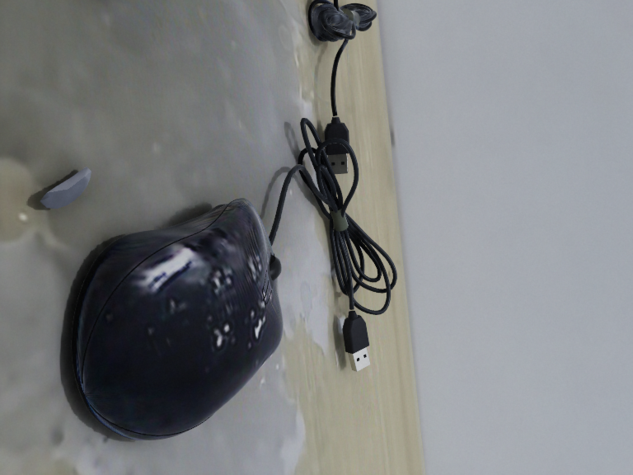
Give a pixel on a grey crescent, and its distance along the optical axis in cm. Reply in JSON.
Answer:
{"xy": [73, 190], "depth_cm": 16.7}

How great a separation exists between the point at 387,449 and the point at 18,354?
0.34 meters

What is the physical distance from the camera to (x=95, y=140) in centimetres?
18.2

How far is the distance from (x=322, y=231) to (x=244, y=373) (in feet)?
0.56

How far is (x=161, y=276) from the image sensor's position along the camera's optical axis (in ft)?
0.56

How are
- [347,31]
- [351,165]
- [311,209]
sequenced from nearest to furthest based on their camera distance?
1. [311,209]
2. [347,31]
3. [351,165]

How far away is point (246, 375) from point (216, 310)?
2.8 cm

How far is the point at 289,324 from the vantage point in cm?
30.0

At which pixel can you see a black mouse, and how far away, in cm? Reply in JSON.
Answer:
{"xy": [180, 320], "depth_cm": 17.0}

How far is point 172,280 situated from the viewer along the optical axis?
0.561ft

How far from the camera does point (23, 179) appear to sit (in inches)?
6.16

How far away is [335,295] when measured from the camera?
36.5cm

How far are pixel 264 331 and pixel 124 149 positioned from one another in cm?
7.4

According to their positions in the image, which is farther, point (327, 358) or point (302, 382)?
point (327, 358)

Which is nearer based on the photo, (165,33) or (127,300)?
(127,300)

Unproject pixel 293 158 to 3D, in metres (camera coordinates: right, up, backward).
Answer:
(-0.013, 0.042, -0.321)

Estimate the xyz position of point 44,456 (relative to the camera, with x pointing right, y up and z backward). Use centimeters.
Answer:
(-7.0, -5.6, -15.6)

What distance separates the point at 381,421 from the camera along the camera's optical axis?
1.409 ft

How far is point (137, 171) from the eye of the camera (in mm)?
200
